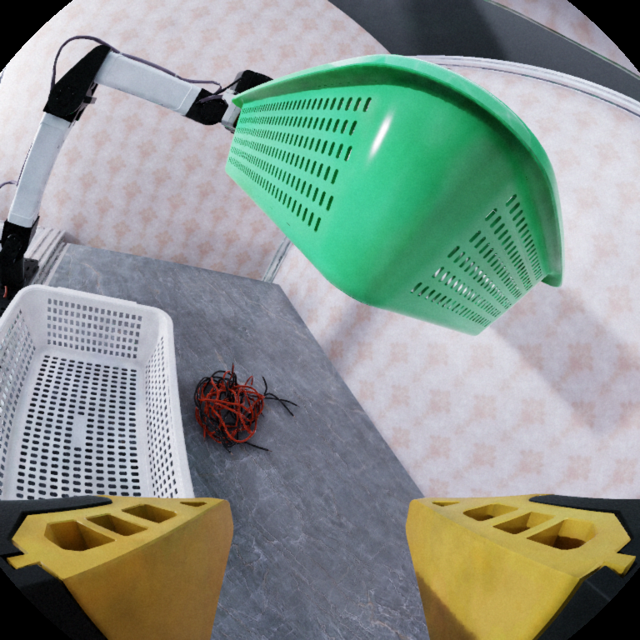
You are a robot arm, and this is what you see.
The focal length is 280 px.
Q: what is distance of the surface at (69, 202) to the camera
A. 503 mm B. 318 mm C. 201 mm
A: A
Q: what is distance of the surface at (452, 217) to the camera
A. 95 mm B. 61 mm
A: A
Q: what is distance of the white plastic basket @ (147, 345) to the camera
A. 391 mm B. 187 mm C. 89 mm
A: A
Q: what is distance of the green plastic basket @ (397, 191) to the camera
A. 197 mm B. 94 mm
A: B
